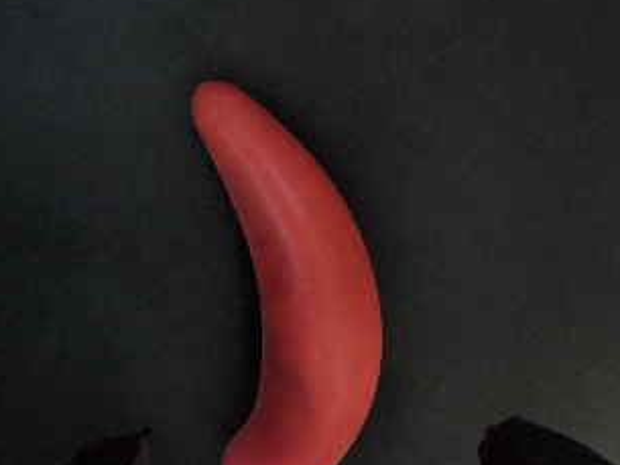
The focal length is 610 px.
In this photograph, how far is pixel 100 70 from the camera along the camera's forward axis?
0.09 m

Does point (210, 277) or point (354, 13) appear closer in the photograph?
point (354, 13)

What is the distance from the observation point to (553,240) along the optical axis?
11.0cm

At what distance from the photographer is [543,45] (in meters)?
0.09

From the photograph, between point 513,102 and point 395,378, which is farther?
point 395,378

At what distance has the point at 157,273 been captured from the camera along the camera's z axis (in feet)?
0.36

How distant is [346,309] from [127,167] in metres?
0.04

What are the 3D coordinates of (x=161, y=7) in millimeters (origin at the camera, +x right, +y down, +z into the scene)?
(-22, -35, 87)

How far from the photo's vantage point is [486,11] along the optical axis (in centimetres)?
8.8

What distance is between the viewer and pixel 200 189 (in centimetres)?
10.2

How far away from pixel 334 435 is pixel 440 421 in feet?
0.12

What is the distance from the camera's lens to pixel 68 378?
0.12 meters

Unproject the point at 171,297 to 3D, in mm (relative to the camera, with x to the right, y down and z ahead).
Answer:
(-26, 12, 113)

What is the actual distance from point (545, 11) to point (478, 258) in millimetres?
47

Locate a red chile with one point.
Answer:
(316, 384)

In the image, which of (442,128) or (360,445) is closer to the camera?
(442,128)

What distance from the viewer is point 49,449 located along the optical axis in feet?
0.45
